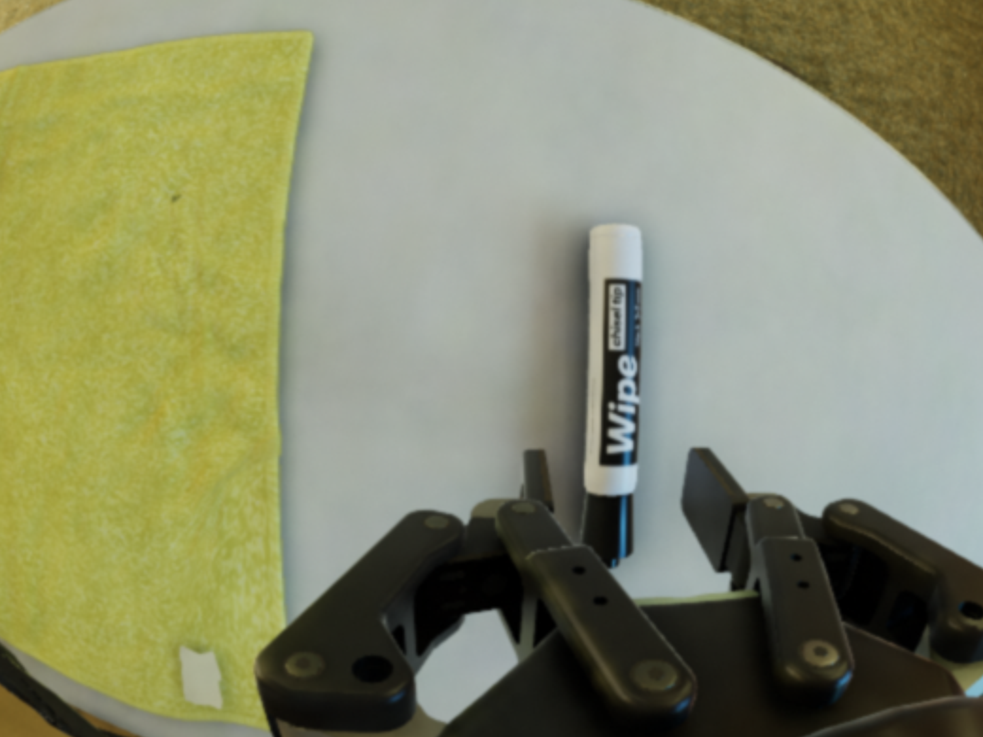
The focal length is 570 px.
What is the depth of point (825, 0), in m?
1.001
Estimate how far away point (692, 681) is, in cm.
6.1
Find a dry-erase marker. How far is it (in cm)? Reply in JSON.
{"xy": [602, 448], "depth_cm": 18.5}
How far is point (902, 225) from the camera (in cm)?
21.2
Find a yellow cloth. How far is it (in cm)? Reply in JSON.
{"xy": [138, 562], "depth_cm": 19.0}
